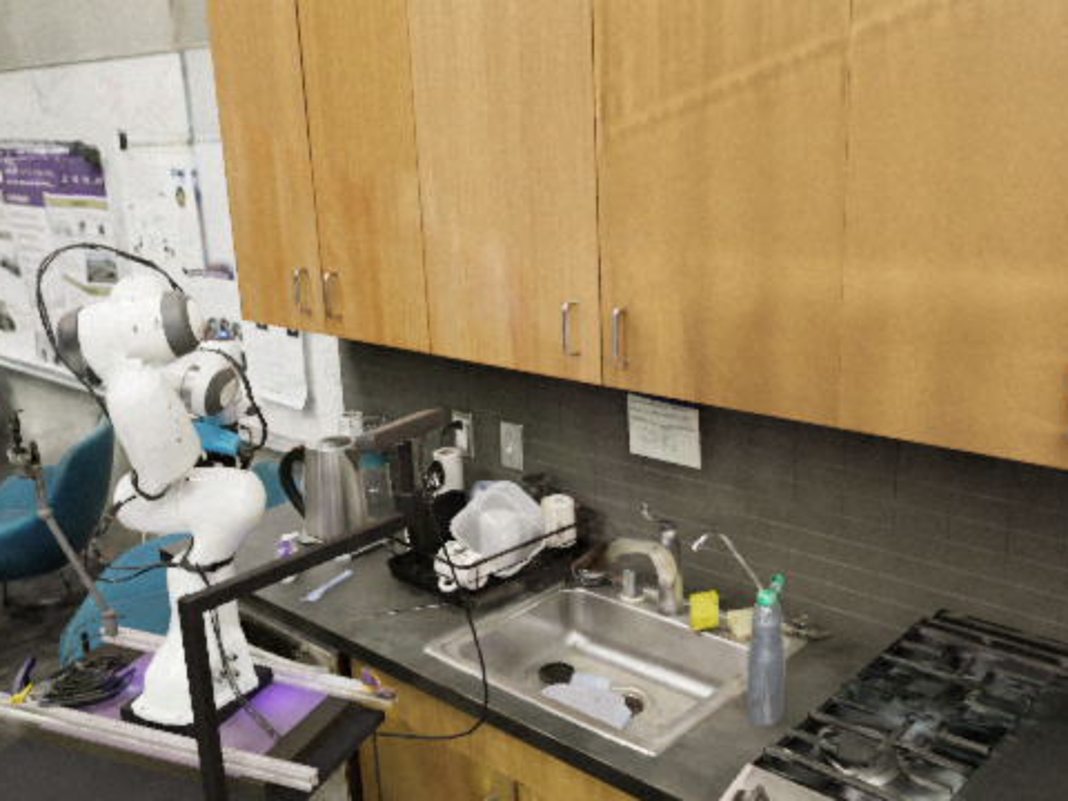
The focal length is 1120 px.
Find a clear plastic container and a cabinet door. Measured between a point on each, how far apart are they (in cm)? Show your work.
Clear plastic container: at (508, 517), depth ≈ 232.7 cm
Cabinet door: at (370, 45), depth ≈ 223.1 cm
Gap across the image ≈ 99.0 cm
Depth gap = 232.7 − 223.1 = 9.6 cm
Total distance = √(gap across the image² + depth gap²) = √(99.0² + 9.6²) = 99.5 cm
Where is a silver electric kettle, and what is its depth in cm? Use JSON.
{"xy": [339, 501], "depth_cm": 264.1}
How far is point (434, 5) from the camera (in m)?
2.08
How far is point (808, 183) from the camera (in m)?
1.64
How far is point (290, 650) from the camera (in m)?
2.36
